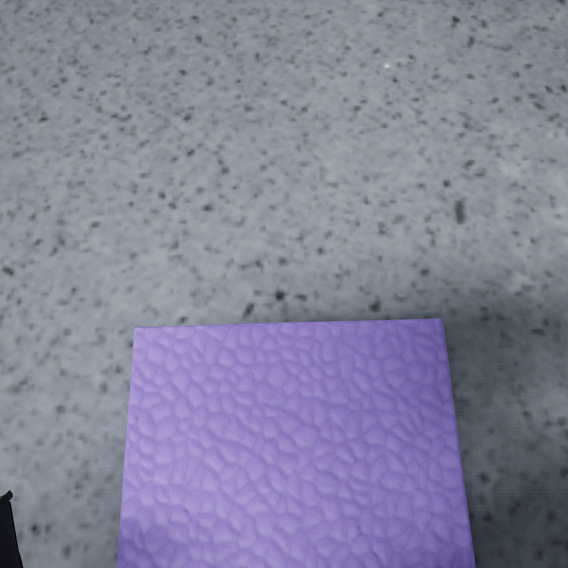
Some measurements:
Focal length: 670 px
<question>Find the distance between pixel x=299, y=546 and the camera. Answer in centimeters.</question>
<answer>11.4</answer>
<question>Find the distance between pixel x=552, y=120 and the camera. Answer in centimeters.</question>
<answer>22.7</answer>
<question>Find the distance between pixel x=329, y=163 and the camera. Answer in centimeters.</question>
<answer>22.0</answer>
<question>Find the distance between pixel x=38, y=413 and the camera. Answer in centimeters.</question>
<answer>18.6</answer>
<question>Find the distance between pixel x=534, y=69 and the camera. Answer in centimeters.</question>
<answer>23.6</answer>
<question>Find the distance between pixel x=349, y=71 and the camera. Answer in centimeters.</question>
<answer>23.6</answer>
